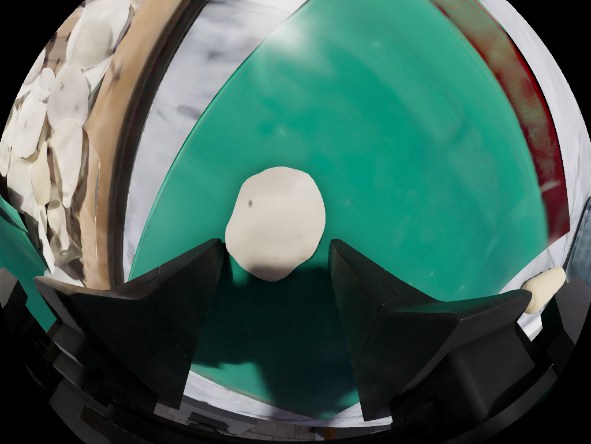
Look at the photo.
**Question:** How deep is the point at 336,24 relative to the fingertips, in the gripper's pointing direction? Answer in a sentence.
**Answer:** The approach depth from the fingertips to the point at 336,24 is about 0.013 m.

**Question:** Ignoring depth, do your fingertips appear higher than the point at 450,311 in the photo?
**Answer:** Yes.

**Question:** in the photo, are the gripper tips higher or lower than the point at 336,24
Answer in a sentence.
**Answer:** The gripper tips are lower in the photo.

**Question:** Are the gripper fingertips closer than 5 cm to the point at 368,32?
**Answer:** No.

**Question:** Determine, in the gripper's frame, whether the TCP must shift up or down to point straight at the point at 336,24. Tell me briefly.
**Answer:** Shift up.

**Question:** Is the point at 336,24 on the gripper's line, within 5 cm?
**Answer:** No.

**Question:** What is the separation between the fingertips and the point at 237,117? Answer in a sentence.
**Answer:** From the end effector fingertips to the point at 237,117 it is 0.062 m.

